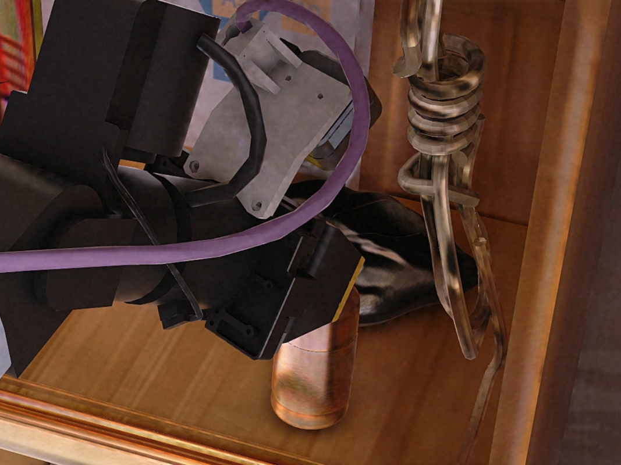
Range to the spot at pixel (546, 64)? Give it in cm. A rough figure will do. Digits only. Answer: 91
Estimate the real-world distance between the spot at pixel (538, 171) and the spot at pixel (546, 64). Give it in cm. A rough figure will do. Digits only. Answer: 29
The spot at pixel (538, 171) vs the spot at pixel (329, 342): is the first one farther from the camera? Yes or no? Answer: no
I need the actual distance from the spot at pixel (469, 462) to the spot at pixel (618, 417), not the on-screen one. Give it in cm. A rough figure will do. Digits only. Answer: 29
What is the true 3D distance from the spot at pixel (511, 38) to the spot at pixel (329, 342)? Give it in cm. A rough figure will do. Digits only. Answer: 23
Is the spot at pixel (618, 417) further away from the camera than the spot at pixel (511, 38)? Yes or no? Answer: yes
